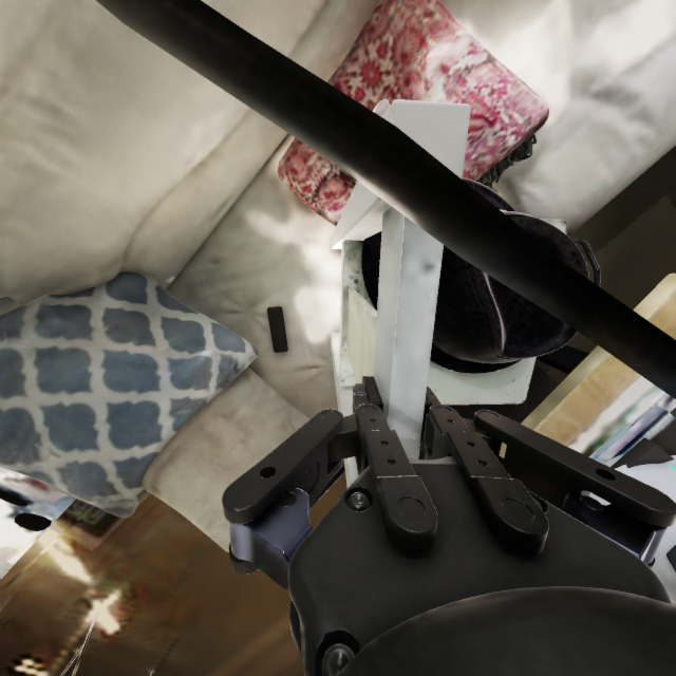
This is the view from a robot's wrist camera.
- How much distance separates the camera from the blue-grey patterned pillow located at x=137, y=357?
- ~48.0 centimeters
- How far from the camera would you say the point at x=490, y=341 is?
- ~27.5 centimeters
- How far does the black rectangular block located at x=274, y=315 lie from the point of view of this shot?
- ~67.9 centimeters
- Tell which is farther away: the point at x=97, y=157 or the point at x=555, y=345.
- the point at x=97, y=157
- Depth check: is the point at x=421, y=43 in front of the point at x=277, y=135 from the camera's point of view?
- yes
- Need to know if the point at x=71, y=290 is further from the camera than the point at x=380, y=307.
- yes
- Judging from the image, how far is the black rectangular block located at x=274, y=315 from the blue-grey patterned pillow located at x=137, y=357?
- ~29.5 centimeters
